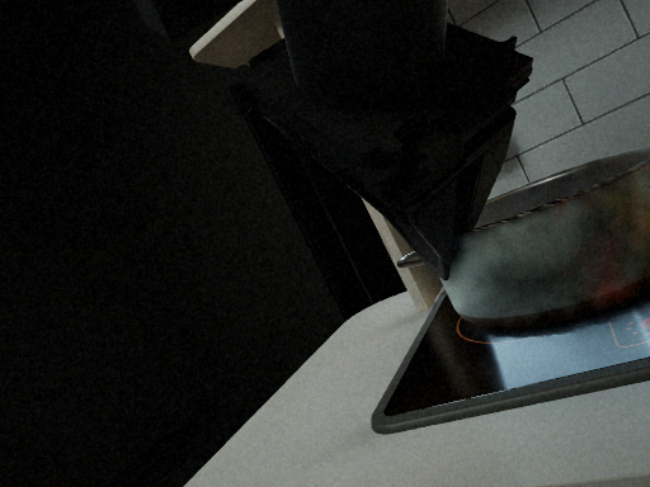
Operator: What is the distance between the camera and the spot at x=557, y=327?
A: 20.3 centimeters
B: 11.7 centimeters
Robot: A: 20.3 centimeters
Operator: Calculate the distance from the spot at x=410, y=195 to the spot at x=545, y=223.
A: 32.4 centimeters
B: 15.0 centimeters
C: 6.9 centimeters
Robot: C: 6.9 centimeters
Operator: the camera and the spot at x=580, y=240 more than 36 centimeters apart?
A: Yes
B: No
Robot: B: No
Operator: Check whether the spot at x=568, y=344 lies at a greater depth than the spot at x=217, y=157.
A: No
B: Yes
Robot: A: No
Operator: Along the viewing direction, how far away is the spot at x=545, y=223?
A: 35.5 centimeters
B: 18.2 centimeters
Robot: B: 18.2 centimeters
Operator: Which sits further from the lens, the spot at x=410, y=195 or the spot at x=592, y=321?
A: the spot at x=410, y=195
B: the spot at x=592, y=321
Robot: B: the spot at x=592, y=321
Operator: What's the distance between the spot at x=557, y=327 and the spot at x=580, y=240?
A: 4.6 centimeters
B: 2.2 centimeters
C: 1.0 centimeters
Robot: A: 4.6 centimeters
